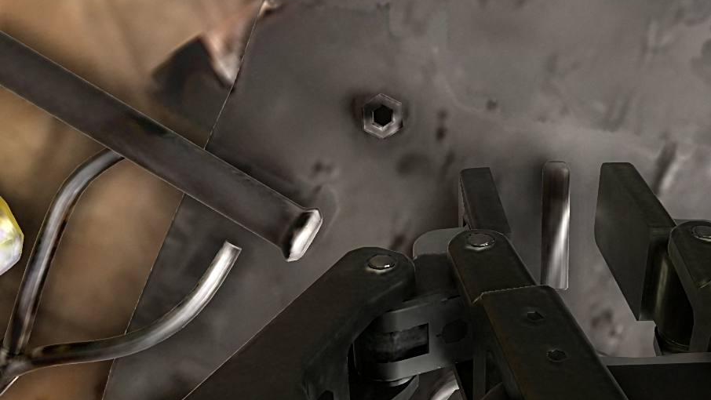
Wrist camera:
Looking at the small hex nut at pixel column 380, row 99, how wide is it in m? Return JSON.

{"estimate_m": 0.010}

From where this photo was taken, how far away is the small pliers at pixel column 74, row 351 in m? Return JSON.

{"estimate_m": 0.185}

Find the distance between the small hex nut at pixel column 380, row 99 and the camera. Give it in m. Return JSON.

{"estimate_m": 0.173}

